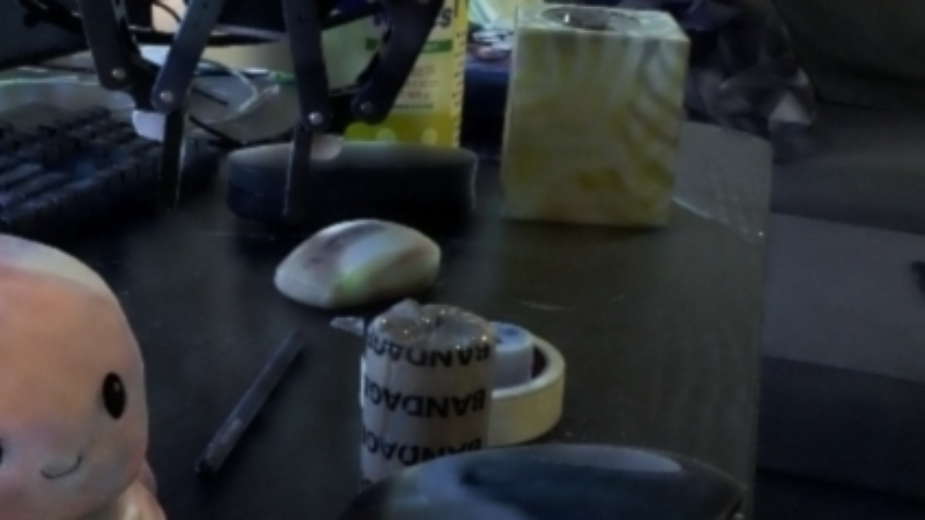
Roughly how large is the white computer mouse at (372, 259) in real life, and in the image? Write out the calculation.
Actual size: about 9.3 cm
Edges: (274, 278), (437, 247)
Size in the image = sqrt((437 - 274)^2 + (278 - 247)^2) = 166 px
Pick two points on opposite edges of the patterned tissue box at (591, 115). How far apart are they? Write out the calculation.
Actual size: about 11.5 cm
Edges: (507, 108), (681, 124)
Size in the image = sqrt((681 - 507)^2 + (124 - 108)^2) = 175 px
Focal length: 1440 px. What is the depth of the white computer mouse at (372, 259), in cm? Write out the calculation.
Distance = focal length * actual size / size in the image = 1440 * 9.3 / 166 = 80.7 cm
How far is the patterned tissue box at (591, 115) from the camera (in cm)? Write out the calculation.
Distance = focal length * actual size / size in the image = 1440 * 11.5 / 175 = 94.6 cm
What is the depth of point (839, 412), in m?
1.573
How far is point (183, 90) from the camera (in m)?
0.536
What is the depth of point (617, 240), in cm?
94.0
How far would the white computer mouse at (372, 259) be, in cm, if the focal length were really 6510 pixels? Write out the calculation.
Distance = focal length * actual size / size in the image = 6510 * 9.3 / 166 = 364.7 cm
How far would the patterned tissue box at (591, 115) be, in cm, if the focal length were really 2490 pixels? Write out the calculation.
Distance = focal length * actual size / size in the image = 2490 * 11.5 / 175 = 163.6 cm
